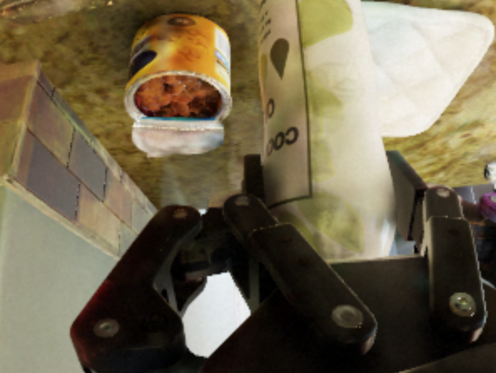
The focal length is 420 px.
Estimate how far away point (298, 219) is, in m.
0.135
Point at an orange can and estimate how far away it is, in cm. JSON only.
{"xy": [194, 49], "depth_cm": 29.3}
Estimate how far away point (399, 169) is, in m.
0.148
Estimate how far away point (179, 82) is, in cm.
31.3
